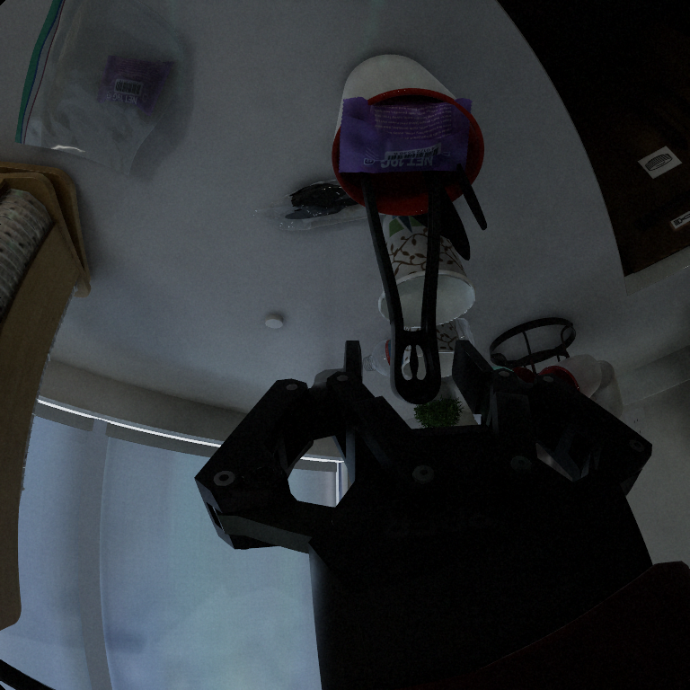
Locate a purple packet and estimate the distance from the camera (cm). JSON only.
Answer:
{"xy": [418, 143], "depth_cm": 14.3}

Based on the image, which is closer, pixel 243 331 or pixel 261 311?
pixel 261 311

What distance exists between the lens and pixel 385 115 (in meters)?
0.136

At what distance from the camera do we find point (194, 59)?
0.562 ft

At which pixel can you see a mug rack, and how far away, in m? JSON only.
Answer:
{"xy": [540, 357], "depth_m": 0.525}

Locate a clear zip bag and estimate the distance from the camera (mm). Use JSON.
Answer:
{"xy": [119, 58], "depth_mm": 138}

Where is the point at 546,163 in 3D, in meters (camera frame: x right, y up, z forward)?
(0.204, 0.183, 0.259)

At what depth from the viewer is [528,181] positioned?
0.282 metres

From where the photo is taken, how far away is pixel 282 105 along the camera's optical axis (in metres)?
0.221

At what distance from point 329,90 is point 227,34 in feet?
0.308

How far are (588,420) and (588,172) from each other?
32.2 centimetres

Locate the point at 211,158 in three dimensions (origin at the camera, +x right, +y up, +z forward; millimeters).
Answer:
(-124, 174, 260)

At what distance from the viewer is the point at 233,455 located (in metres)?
0.083

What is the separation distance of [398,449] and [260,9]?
0.279 meters

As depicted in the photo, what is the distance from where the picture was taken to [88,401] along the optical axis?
2.245 feet

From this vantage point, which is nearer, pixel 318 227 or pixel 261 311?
pixel 318 227

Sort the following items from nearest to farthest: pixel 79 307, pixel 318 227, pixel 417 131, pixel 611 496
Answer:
pixel 611 496 → pixel 417 131 → pixel 318 227 → pixel 79 307

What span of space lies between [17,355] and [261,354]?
44.4 cm

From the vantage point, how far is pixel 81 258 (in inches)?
13.26

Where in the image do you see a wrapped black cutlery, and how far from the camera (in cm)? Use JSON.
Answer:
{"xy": [299, 210], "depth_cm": 30.5}

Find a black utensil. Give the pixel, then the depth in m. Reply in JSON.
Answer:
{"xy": [465, 184], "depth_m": 0.162}

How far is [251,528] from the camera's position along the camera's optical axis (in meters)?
0.074
